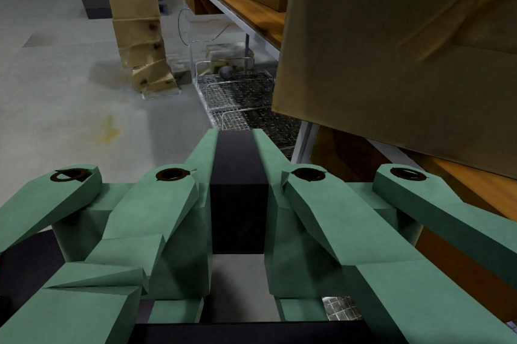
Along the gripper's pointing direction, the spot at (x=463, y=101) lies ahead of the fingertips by 16.1 centimeters.
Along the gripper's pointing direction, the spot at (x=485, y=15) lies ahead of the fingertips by 14.7 centimeters.
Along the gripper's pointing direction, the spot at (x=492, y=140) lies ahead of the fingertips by 15.3 centimeters.
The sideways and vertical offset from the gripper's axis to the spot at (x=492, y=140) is 29.2 centimeters right and 4.1 centimeters down.
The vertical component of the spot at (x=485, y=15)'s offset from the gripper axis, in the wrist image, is 7.6 centimeters up.
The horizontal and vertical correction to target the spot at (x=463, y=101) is 25.0 centimeters right and 0.0 centimeters up.
